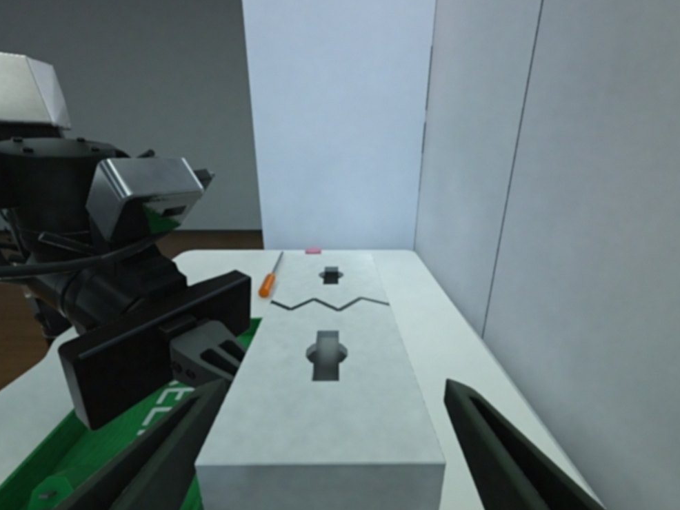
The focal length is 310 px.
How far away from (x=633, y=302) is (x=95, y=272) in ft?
1.17

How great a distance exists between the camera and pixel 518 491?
0.06 m

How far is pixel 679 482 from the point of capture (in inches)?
7.13

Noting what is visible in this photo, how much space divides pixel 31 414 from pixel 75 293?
0.24 metres

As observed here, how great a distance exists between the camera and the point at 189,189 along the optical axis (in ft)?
0.53

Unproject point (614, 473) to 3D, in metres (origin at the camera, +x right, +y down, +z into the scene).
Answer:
(0.200, 0.159, 0.223)

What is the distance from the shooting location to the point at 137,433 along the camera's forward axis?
0.922ft

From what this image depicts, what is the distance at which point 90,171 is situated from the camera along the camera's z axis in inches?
7.07

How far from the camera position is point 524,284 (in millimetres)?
335

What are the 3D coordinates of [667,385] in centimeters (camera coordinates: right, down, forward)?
(20.0, 8.0, 18.8)

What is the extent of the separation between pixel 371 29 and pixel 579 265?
2.126 ft

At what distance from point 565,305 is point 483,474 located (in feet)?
0.85

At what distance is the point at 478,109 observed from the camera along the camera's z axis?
1.449 ft

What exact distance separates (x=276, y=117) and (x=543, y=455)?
78.6 centimetres

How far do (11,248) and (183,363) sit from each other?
0.21 metres

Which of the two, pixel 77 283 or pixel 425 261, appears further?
pixel 425 261

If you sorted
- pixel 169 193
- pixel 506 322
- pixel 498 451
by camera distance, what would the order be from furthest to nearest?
pixel 506 322
pixel 169 193
pixel 498 451

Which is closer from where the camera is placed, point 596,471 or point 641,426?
point 641,426

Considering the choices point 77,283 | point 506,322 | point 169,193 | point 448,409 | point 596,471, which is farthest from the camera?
point 506,322

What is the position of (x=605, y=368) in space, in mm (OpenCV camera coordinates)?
(200, 86, 232)

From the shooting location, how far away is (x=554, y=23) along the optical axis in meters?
0.29

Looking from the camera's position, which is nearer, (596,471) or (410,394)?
(410,394)

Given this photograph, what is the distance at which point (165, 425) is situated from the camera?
8.1cm
